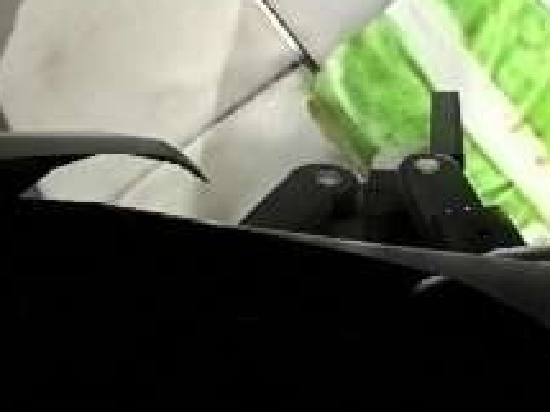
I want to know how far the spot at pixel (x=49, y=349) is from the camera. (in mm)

22 millimeters

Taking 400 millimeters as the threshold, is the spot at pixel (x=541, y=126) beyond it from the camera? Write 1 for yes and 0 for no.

0

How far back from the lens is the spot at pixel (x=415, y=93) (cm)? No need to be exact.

18 centimeters

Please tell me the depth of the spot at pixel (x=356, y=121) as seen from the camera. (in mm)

188 millimeters

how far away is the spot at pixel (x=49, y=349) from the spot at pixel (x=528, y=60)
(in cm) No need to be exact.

19 centimeters

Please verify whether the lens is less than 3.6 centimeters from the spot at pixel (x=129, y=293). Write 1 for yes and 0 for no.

1

